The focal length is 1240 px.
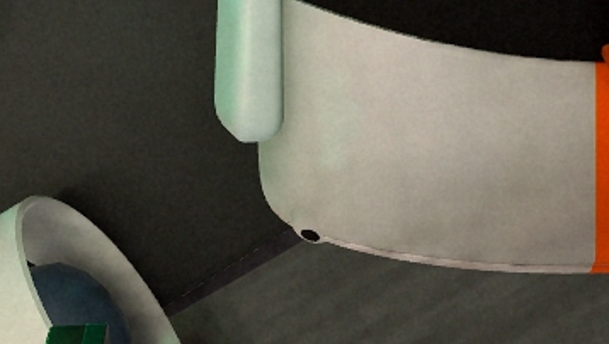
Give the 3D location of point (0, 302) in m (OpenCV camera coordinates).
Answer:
(-0.079, 0.034, 0.318)

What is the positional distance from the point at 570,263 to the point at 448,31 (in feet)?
0.18

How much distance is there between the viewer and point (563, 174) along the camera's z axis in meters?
0.26

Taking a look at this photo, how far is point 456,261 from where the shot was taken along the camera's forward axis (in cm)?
26.6

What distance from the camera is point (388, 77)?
25.9cm

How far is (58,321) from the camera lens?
0.37 m

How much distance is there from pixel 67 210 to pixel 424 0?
160 mm

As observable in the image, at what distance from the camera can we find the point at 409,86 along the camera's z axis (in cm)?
25.8

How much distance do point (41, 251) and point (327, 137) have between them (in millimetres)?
151

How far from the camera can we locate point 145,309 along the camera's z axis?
0.40m

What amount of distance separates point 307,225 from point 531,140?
0.168 feet

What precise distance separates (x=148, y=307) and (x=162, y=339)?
0.01 meters

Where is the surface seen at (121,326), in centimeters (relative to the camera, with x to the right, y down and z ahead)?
(-5.6, 4.8, 38.1)

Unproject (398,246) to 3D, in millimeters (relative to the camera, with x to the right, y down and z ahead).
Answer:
(20, 16, 265)

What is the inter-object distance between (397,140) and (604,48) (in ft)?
0.15

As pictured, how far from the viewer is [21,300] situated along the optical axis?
316 millimetres

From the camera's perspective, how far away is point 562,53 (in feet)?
0.85

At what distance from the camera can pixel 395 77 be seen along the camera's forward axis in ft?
0.85
